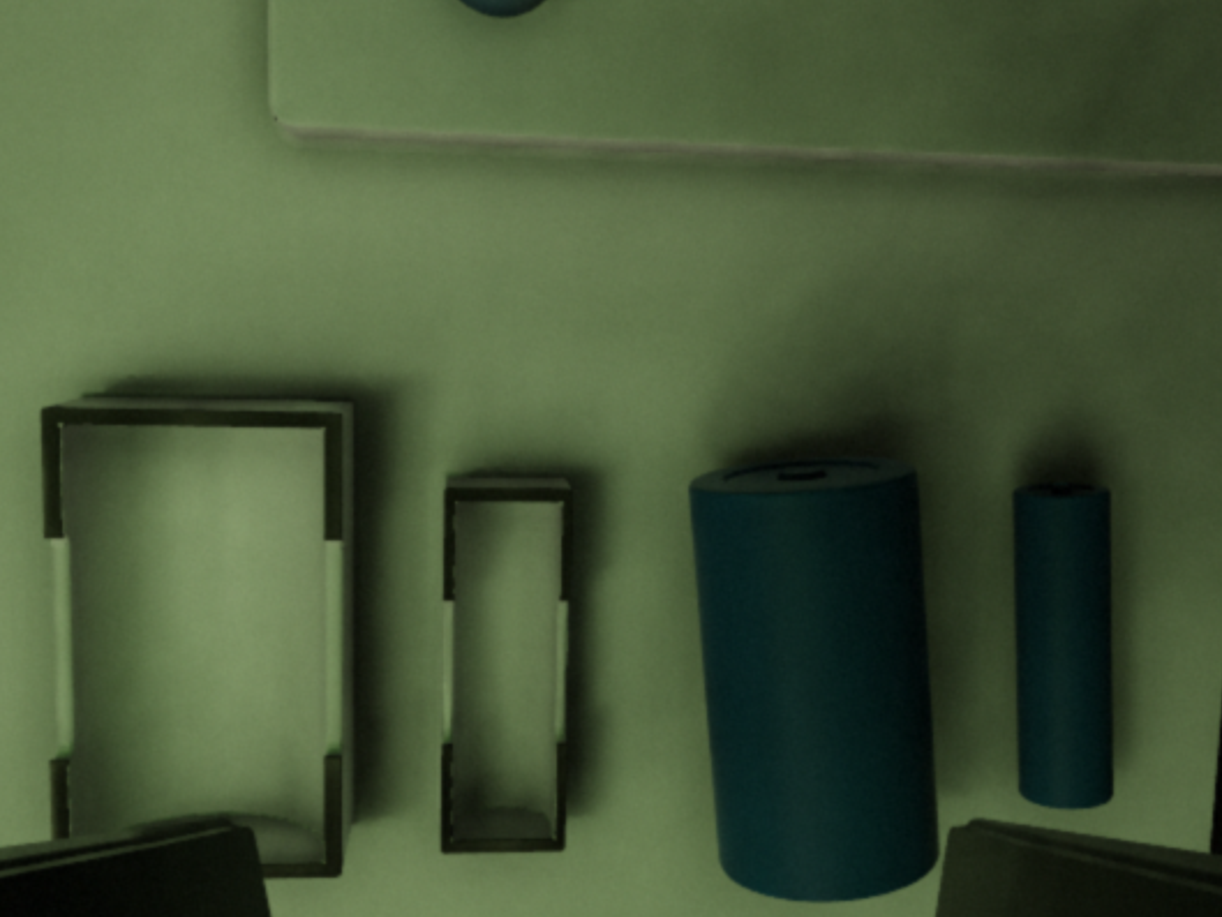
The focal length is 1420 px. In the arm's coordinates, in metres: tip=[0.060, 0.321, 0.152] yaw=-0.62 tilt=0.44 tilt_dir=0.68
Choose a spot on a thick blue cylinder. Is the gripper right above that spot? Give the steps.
Thick blue cylinder: pixel (788, 645)
Spot straight below the gripper: (530, 556)
Gap right in the picture: about 0.033 m
Gap up in the picture: about -0.007 m
Picture right, in the arm's axes = (cos(yaw), sin(yaw)) = (cos(-0.62), sin(-0.62)) = (0.814, -0.581)
Picture up, in the arm's axes = (-sin(yaw), cos(yaw)) = (0.581, 0.814)
Move = gap right * picture right + gap up * picture up = 0.033 * (0.814, -0.581) + (-0.007) * (0.581, 0.814) = (0.023, -0.025) m
Goal = tip + move = (0.060, 0.321) + (0.023, -0.025) = (0.083, 0.296) m
Distance to move = sqrt(0.023^2 + (-0.025)^2) = 0.034 m
Lined up (within 0.02 m)? 0.034 >= 0.02, so no
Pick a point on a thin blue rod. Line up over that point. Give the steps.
Thin blue rod: pixel (1054, 610)
Spot straight below the gripper: (530, 556)
Gap right in the picture: about 0.078 m
Gap up in the picture: about -0.008 m
Picture right, in the arm's axes = (cos(yaw), sin(yaw)) = (cos(-0.62), sin(-0.62)) = (0.814, -0.581)
Picture up, in the arm's axes = (-sin(yaw), cos(yaw)) = (0.581, 0.814)
Move = gap right * picture right + gap up * picture up = 0.078 * (0.814, -0.581) + (-0.008) * (0.581, 0.814) = (0.059, -0.052) m
Goal = tip + move = (0.060, 0.321) + (0.059, -0.052) = (0.119, 0.269) m
Distance to move = sqrt(0.059^2 + (-0.052)^2) = 0.079 m
Lined up before the move (within 0.02 m)? 0.079 >= 0.02, so no
